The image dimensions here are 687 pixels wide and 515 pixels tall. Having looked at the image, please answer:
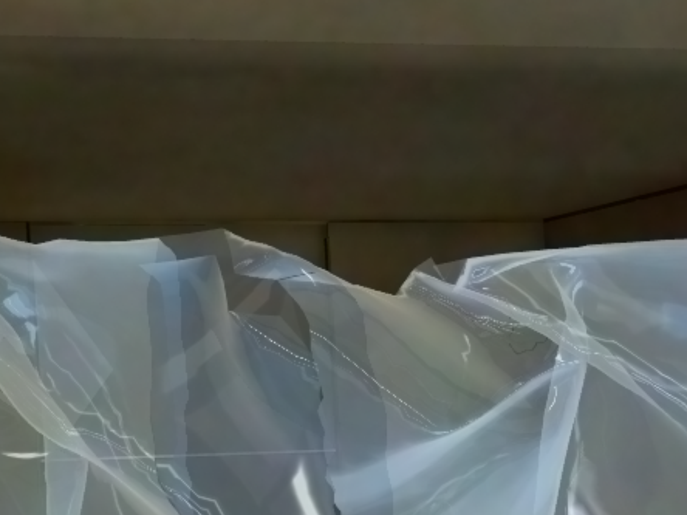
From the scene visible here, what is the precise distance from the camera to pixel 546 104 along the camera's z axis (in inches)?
7.71

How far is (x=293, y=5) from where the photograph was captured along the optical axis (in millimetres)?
149

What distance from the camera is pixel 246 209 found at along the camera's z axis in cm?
37.0

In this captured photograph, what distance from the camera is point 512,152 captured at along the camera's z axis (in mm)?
253

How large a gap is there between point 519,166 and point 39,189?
0.15m

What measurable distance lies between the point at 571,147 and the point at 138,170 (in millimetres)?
116

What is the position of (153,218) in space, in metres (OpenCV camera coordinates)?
(-0.080, -0.016, 0.396)

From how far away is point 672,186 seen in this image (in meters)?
0.33

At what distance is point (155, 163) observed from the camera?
0.828 feet

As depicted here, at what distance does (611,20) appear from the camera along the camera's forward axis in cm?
16.1

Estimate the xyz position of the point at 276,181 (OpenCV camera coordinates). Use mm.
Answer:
(-21, -24, 294)

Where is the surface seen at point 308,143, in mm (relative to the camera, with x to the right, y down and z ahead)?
(-9, -28, 230)

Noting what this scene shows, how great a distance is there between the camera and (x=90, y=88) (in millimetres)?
170

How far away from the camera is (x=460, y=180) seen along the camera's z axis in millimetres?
303
